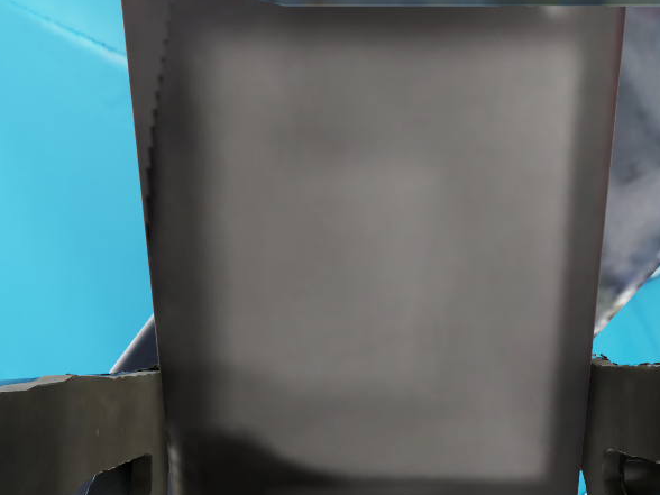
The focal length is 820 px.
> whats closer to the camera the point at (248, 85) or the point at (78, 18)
point at (248, 85)
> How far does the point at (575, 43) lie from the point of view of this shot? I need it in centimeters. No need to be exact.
9
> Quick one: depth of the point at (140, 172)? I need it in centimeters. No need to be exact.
9
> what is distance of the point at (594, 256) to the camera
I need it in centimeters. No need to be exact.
9
